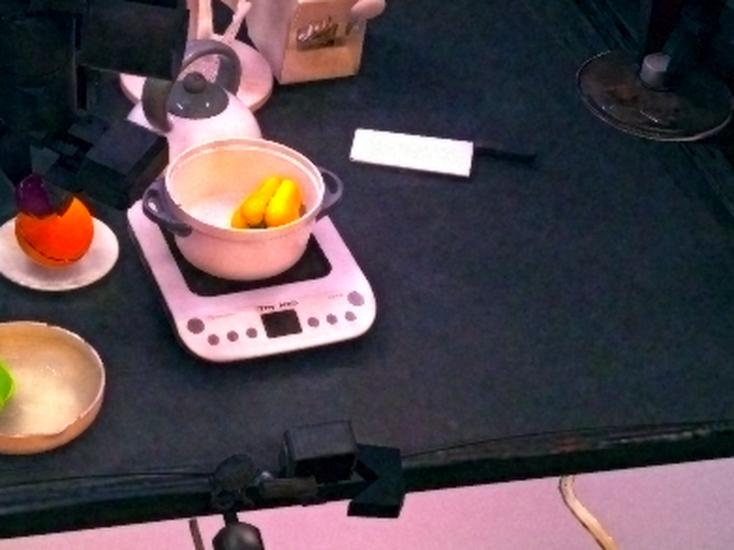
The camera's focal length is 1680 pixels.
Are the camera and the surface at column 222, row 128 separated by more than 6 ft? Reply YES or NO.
NO.
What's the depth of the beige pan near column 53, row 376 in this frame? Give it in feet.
Somewhere near 3.9 ft.
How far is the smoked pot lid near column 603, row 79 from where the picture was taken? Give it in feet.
4.2 ft, roughly.
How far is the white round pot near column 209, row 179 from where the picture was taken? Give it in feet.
Close to 4.3 ft.
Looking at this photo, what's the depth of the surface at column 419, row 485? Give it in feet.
Looks like 3.9 ft.
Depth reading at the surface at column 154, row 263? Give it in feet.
4.1 ft or so.
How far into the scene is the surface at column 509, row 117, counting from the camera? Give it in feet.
Estimated at 5.0 ft.
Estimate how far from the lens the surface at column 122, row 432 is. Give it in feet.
I'd say 3.8 ft.
